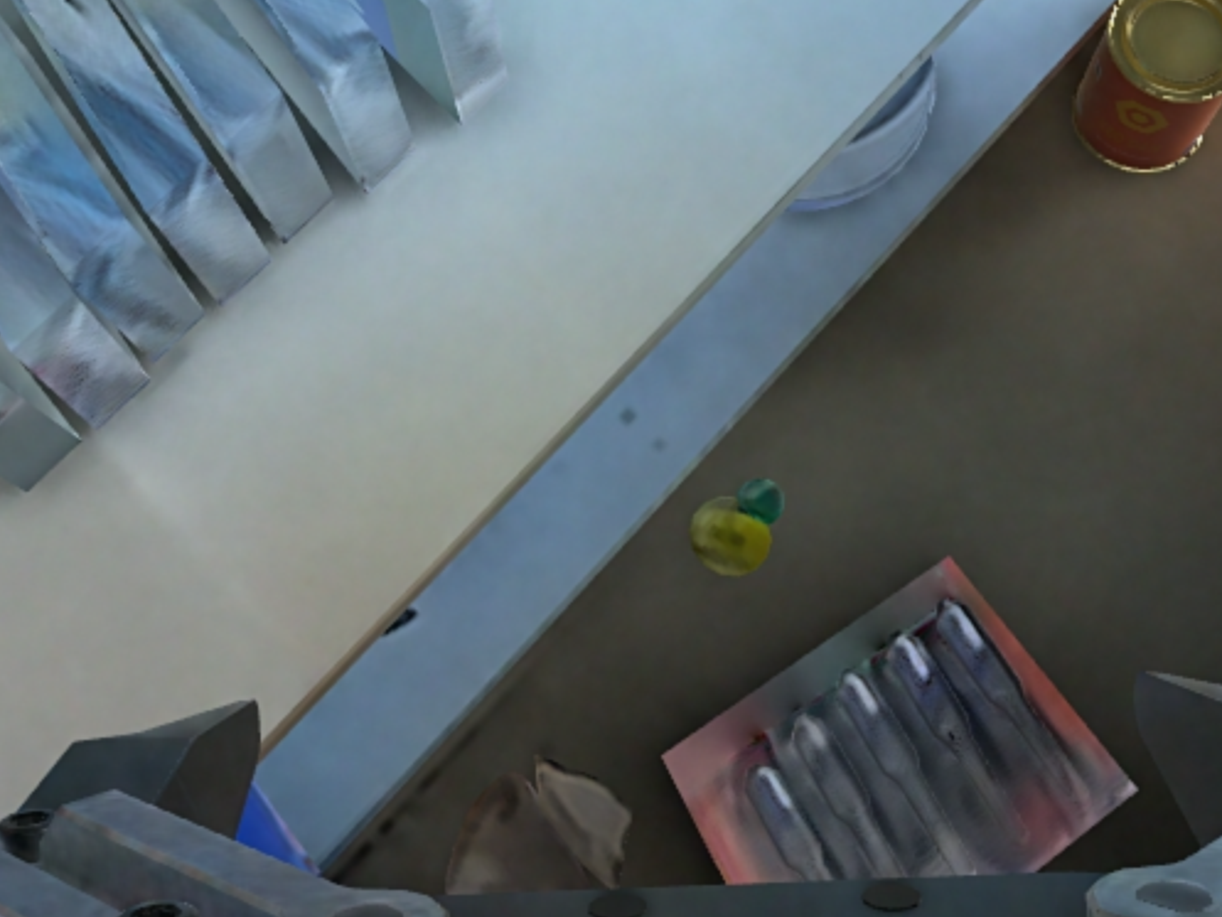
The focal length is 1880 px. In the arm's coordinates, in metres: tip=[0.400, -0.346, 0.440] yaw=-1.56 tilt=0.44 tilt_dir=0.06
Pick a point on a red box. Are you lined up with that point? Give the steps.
Red box: at (812, 775)
Going straight down, the gripper lands at: (676, 872)
Error right in the image ≈ 0.048 m
Error up in the image ≈ 0.028 m
Image right, in the arm's axes = (cos(yaw), sin(yaw)) = (cos(-1.56), sin(-1.56)) = (0.011, -1.000)
Image up, in the arm's axes = (-sin(yaw), cos(yaw)) = (1.000, 0.011)
Move = error right × image right + error up × image up = 0.048 × (0.011, -1.000) + 0.028 × (1.000, 0.011) = (0.029, -0.048) m
Goal = tip + move = (0.400, -0.346) + (0.029, -0.048) = (0.429, -0.394) m
Length of the move = √(0.029² + (-0.048)²) = 0.056 m
Lined up (within 0.02 m)? 0.056 ≥ 0.02, so no
